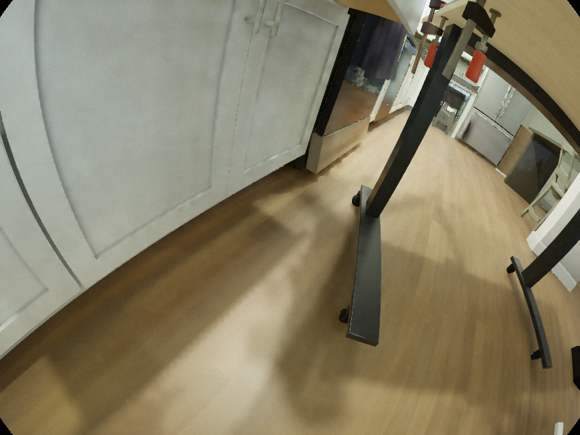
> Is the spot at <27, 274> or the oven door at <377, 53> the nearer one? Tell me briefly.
The spot at <27, 274>, by the look of it.
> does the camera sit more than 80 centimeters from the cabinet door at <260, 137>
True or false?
false
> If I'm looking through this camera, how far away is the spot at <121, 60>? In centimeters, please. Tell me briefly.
Looks like 23.5 centimeters.
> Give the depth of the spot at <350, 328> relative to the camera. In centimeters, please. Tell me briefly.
Approximately 50.0 centimeters.
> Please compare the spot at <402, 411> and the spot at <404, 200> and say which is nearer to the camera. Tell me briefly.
The spot at <402, 411> is in front.
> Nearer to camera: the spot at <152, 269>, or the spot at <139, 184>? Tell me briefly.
Closer: the spot at <139, 184>
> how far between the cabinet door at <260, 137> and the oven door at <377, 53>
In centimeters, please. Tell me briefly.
Looks like 56.4 centimeters.
